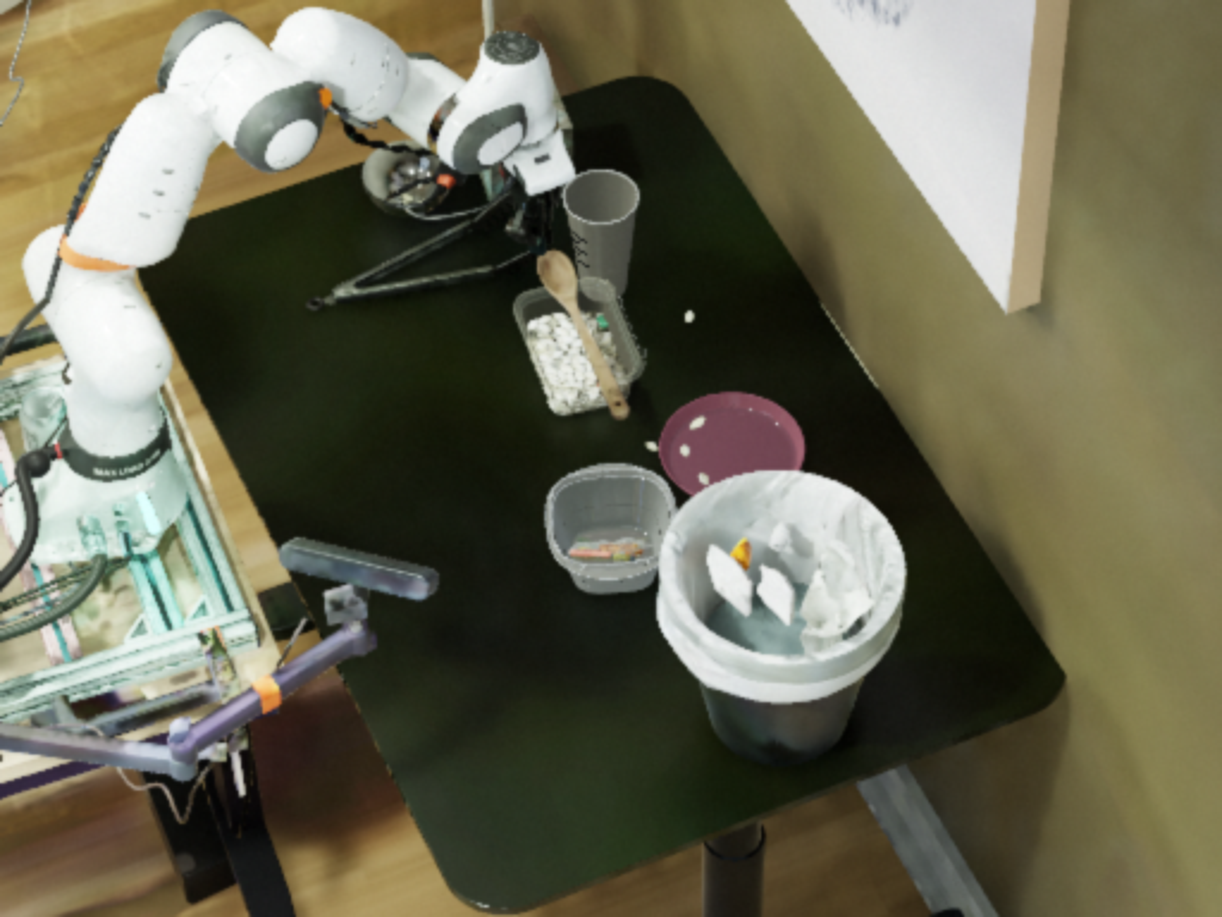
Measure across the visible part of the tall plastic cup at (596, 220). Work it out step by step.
True span ≈ 14.1 cm
Edge pixels: (589, 276), (604, 169)
Span in the image = √((604 - 589)² + (276 - 169)²) = 108 px
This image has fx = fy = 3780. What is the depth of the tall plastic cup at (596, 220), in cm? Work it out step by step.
Distance from the camera = focal length · true span / span in the image = 3780 · 14.1 / 108 = 493.5 cm
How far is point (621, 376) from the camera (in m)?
4.861
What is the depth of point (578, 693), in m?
4.574
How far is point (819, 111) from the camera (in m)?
4.743
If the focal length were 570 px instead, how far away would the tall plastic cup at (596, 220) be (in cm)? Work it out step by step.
Distance from the camera = focal length · true span / span in the image = 570 · 14.1 / 108 = 74.4 cm
